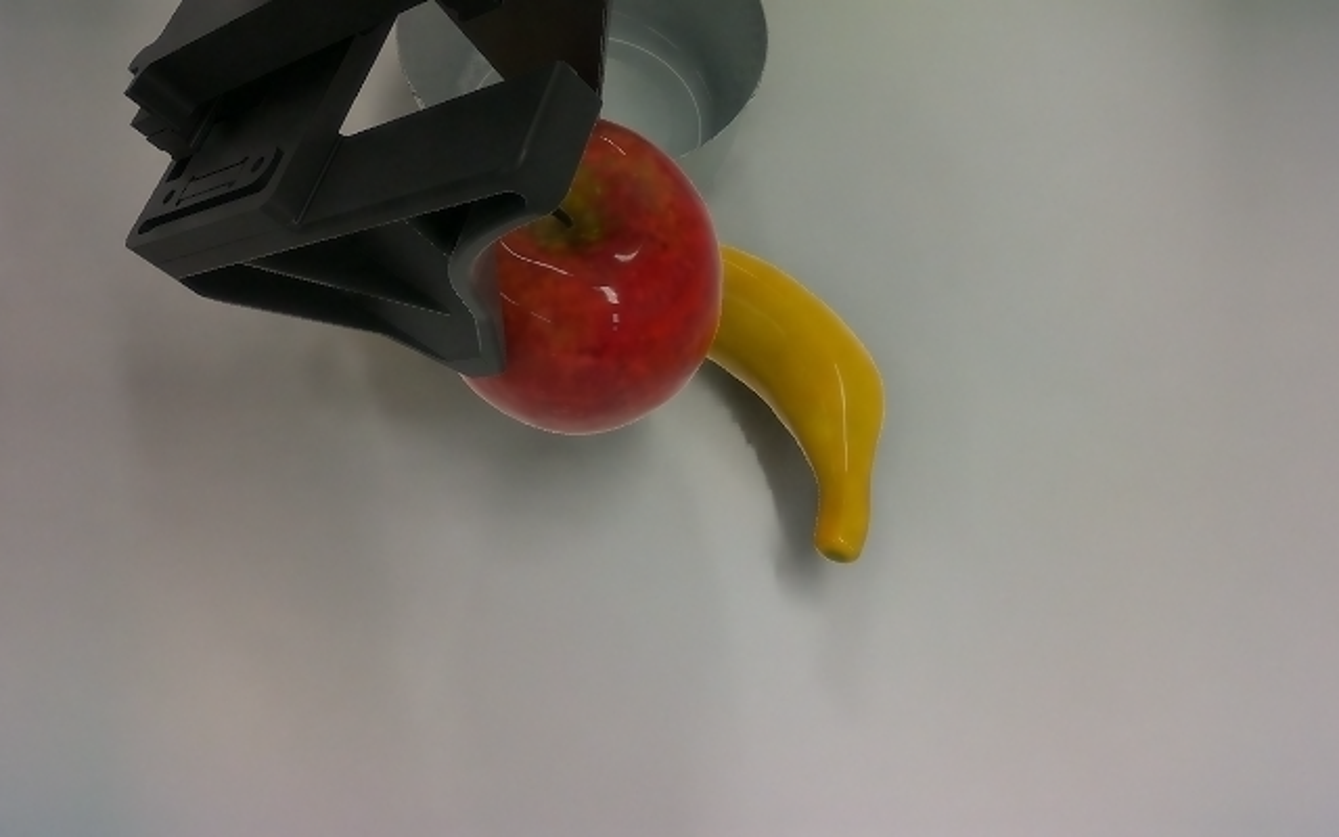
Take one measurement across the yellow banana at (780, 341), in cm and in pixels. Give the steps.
True size ≈ 8.7 cm
Edge pixels: (727, 246), (870, 499)
Size in pixels = √((870 − 727)² + (499 − 246)²) = 291 px
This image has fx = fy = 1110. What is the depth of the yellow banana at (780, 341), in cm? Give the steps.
Depth = focal length × true size ÷ size in pixels = 1110 × 8.7 ÷ 291 = 33.2 cm
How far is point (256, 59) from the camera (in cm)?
18.4
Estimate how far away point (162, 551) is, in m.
0.324
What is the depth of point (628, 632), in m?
0.322
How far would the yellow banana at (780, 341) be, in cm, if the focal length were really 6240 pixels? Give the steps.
Depth = focal length × true size ÷ size in pixels = 6240 × 8.7 ÷ 291 = 186.6 cm
